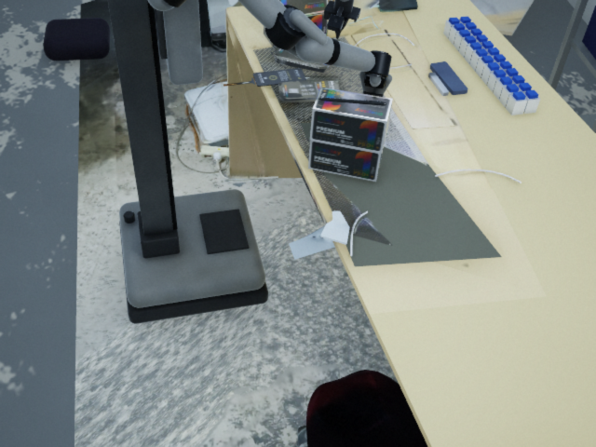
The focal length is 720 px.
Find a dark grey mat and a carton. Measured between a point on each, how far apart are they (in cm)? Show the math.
Dark grey mat: pixel (425, 224), depth ~ 182.4 cm
Carton: pixel (362, 129), depth ~ 181.3 cm
Offset across the image ~ 28.8 cm
Depth offset = 182.4 - 181.3 = 1.1 cm
Straight-line distance = sqrt(offset across the image**2 + depth offset**2) = sqrt(28.8**2 + 1.1**2) = 28.8 cm
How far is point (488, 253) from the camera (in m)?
1.764
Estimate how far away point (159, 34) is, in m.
1.914
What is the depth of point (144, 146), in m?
2.177
